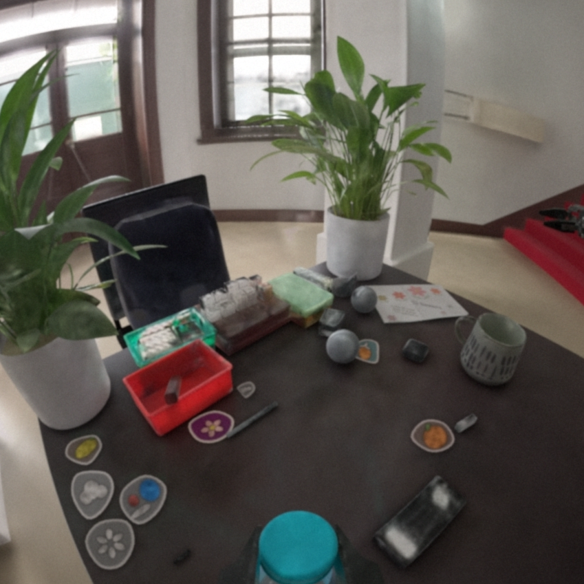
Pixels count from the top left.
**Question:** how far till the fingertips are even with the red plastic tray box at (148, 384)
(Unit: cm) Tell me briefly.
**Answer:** 34.2 cm or so.

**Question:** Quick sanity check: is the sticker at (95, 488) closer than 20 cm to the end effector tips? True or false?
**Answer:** False.

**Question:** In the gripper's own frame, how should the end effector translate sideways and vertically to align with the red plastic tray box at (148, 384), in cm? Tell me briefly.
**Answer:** Move 21.5 cm left and 4.1 cm down.

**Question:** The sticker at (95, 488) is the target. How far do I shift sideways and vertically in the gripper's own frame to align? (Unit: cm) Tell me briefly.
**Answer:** Shift 25.2 cm left and 15.1 cm down.

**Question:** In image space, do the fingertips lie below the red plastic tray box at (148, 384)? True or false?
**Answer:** True.

